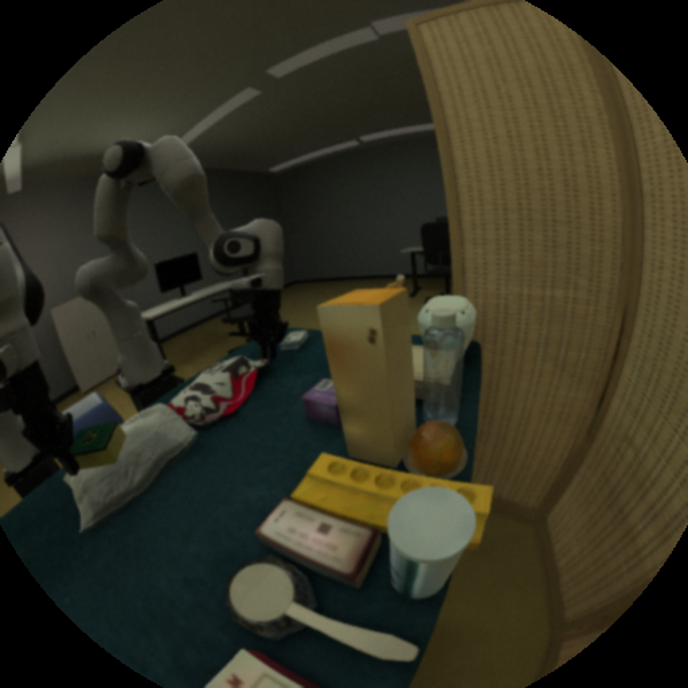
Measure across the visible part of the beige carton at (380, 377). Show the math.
Physical size ≈ 9.9 cm
Edge pixels: (333, 382), (413, 374)
Apparent size = √((413 − 333)² + (382 − 374)²) = 80 px
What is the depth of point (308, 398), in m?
0.430
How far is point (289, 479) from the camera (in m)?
0.328
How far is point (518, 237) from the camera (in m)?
0.500
